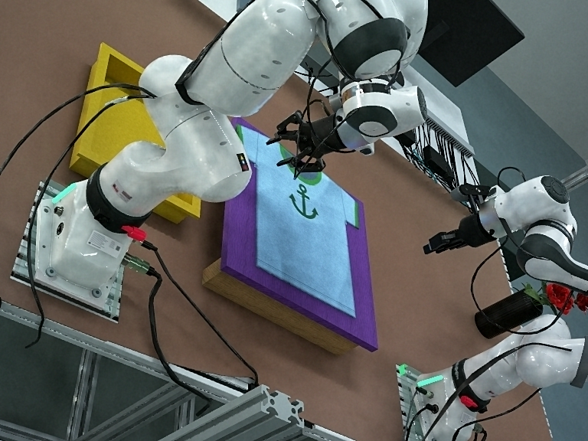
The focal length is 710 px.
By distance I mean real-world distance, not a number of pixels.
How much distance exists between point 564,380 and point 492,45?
1.691 meters

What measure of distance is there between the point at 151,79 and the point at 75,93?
1.567 ft

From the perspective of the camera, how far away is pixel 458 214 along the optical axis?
2707 mm

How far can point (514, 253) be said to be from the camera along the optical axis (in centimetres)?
322.4

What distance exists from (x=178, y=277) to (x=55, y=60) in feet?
1.777

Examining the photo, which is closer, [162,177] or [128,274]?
[162,177]

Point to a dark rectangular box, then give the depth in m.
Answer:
(439, 161), 2.788 m

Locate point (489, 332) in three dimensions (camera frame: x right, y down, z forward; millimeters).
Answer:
(636, 365, 2323)

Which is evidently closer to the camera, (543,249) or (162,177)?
(162,177)

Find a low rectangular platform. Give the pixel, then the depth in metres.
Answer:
[295,314], 1.589 metres

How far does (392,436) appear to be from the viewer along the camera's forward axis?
1.719 meters

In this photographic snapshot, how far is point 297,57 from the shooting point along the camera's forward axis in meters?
0.959

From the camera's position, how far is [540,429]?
2.296 metres

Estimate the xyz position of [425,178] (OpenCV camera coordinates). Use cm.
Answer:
(48.8, -15.5, 265.5)

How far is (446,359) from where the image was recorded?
6.870ft

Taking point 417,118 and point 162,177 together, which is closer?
point 162,177

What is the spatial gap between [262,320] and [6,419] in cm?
77.9

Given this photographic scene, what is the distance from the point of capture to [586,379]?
163.4cm

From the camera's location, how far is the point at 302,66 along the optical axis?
2.406m
